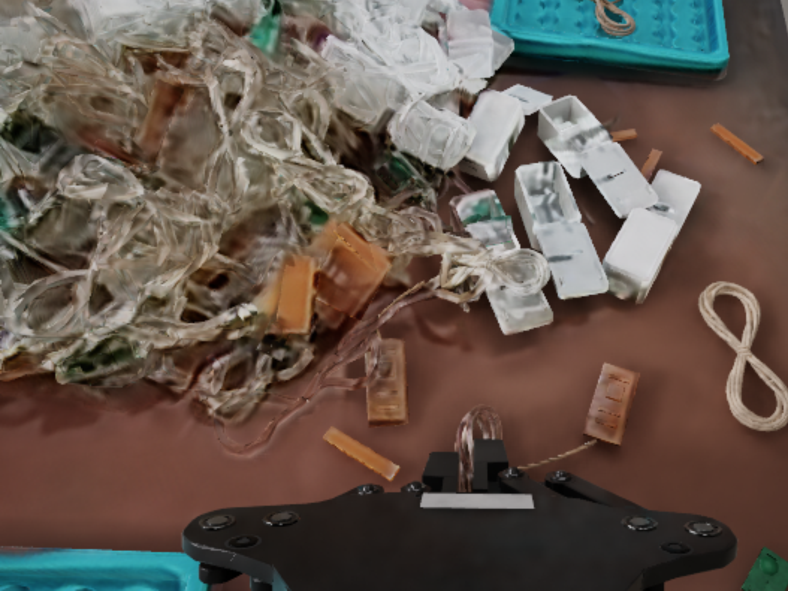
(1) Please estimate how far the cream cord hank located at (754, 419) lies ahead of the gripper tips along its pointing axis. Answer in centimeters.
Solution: 0.9
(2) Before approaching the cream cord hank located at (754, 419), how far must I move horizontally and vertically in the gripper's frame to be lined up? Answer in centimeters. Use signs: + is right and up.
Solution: (7.8, 1.1)
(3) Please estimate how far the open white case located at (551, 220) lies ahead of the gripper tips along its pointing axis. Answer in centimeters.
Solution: 5.6
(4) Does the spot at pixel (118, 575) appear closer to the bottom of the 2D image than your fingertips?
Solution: yes
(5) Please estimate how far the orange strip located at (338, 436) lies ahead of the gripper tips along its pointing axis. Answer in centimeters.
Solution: 0.7
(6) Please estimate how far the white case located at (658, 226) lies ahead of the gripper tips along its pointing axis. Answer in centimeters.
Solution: 4.0
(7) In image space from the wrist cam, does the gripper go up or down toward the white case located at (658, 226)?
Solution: up
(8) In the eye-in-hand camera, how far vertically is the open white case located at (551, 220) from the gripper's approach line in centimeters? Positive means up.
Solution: 6.5
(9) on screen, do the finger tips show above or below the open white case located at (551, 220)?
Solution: below
